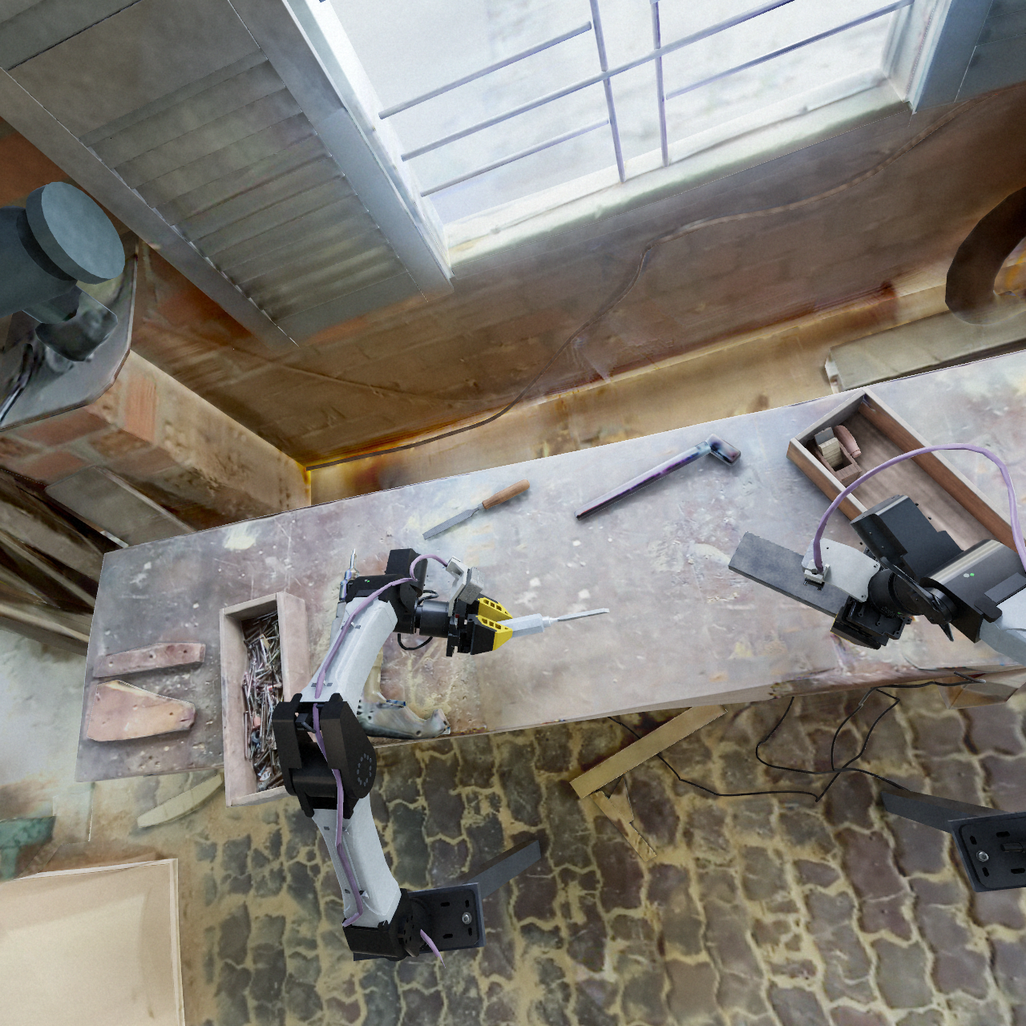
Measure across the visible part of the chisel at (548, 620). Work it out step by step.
Actual size ≈ 15.5 cm
Endpoints: (512, 628), (609, 609)
Size in pixels = sqrt((609 - 512)^2 + (628 - 609)^2) = 99 px
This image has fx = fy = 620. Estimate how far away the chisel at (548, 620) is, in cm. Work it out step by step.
Distance = focal length * actual size / size in pixels = 620 * 15.5 / 99 = 97.1 cm
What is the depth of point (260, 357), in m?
1.601
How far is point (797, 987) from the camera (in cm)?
136.5
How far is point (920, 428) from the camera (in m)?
0.990
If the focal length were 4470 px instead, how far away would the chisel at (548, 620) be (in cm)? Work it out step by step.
Distance = focal length * actual size / size in pixels = 4470 * 15.5 / 99 = 699.8 cm
